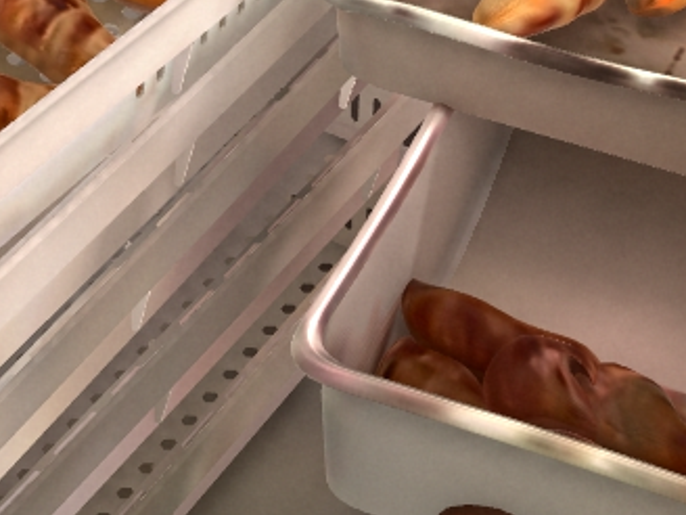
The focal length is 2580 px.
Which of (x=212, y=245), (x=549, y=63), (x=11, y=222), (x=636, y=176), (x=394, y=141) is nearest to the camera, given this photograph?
(x=549, y=63)

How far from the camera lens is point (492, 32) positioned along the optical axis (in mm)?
843

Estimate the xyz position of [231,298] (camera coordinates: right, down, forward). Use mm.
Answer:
(-44, 16, 1018)

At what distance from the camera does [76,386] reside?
38.33 inches

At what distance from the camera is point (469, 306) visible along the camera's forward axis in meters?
0.85

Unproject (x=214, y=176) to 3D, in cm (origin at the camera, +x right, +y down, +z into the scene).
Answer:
(-4.9, -3.1, 98.4)

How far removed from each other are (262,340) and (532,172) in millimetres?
230

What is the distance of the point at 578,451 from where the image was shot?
2.451ft

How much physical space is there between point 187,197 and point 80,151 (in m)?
0.07

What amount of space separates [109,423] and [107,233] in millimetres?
71

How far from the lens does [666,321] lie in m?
0.89

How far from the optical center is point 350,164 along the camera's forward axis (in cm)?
107.6

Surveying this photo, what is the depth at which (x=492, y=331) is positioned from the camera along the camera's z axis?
2.782 feet

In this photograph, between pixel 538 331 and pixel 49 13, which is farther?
pixel 49 13

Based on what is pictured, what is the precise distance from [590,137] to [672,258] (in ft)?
0.26

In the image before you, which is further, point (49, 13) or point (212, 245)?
point (212, 245)

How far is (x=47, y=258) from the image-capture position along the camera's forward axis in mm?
885
